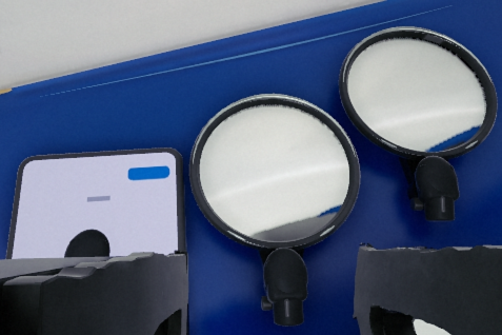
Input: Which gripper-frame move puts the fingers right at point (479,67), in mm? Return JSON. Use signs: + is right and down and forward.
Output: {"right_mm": 122, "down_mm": -44, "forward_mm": 153}
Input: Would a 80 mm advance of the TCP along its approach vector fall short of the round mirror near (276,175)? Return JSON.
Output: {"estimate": true}
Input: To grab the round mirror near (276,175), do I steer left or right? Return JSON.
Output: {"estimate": "right"}
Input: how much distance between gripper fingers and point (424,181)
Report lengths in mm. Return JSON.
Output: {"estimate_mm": 136}
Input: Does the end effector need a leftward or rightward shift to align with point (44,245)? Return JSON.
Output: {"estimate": "left"}
